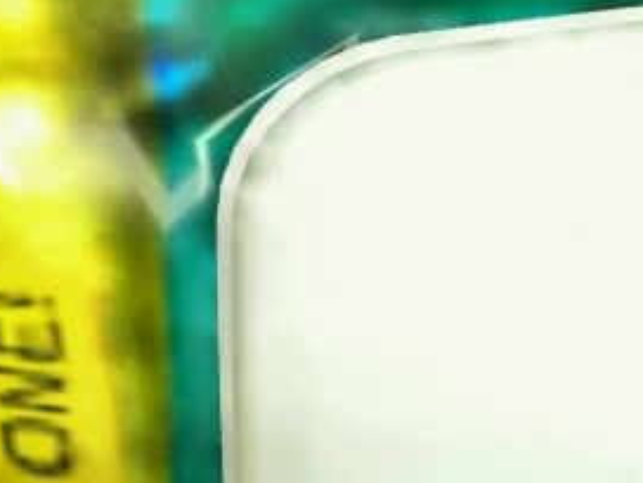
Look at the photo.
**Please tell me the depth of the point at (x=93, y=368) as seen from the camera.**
10.3 centimetres

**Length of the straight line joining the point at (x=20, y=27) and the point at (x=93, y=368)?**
2.4 centimetres

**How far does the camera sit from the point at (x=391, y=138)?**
9.8 centimetres

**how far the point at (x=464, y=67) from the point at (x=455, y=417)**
2.5 centimetres

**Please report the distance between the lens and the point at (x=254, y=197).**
9.8 centimetres

